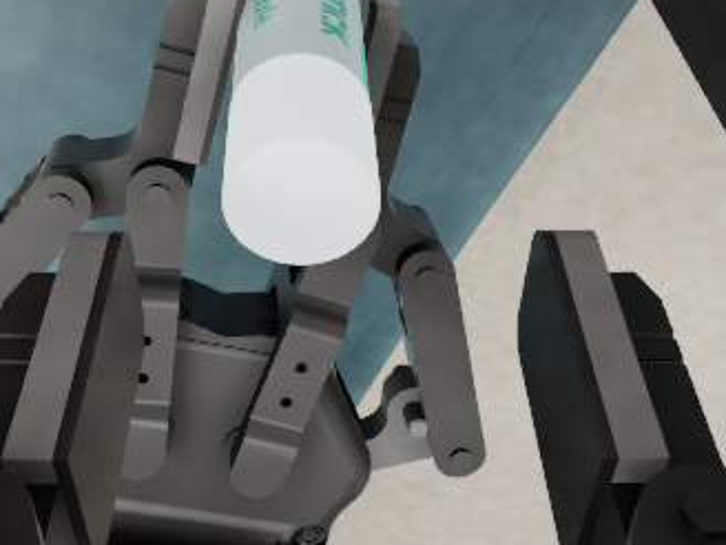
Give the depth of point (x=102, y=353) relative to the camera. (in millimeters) 113mm.
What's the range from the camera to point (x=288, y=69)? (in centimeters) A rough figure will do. About 16cm.
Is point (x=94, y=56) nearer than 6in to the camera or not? nope
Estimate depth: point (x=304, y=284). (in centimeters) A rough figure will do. Its depth is about 21cm.
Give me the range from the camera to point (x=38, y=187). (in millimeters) 192mm from the camera.
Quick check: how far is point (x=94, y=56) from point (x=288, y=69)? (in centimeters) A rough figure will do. The distance is about 25cm.
